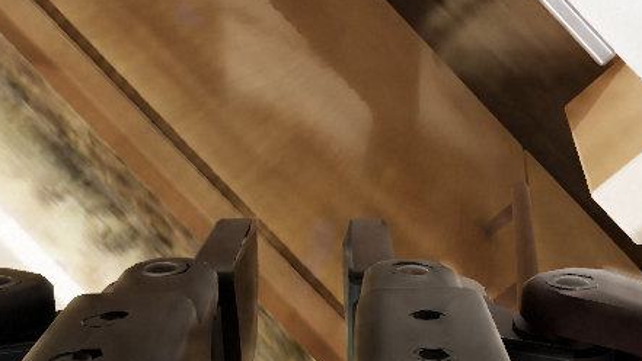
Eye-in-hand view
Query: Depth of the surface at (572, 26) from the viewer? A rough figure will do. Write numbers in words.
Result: Twenty-four centimetres
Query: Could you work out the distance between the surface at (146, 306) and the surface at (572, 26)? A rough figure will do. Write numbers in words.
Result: Twenty centimetres
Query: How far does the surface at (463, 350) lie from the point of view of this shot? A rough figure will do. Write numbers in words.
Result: Six centimetres
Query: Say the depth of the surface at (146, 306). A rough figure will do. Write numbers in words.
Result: Seven centimetres
